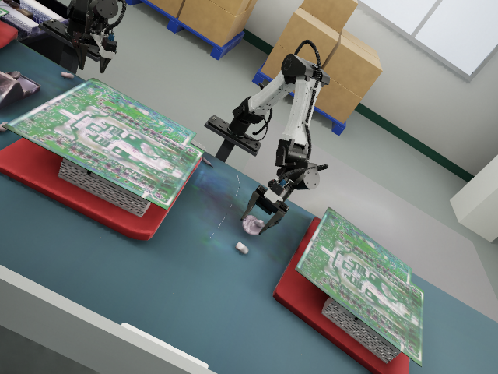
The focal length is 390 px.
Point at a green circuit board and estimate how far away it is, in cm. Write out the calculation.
Position in the image: (138, 153)
Edge pixels: (38, 106), (182, 185)
Size in the image = sqrt((182 - 38)**2 + (185 - 106)**2) = 164 px
Actual size ~ 35.9 cm
Depth = focal length * actual size / size in the image = 390 * 35.9 / 164 = 85.4 cm
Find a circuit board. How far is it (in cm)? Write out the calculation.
Position in the image: (358, 307)
Edge pixels: (306, 246), (422, 333)
Size in the image = sqrt((422 - 306)**2 + (333 - 246)**2) = 145 px
Actual size ~ 35.8 cm
Depth = focal length * actual size / size in the image = 390 * 35.8 / 145 = 96.3 cm
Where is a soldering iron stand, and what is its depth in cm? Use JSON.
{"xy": [3, 94], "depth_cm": 90.1}
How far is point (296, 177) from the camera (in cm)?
103.0
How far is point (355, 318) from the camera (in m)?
0.900
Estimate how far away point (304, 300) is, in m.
0.947
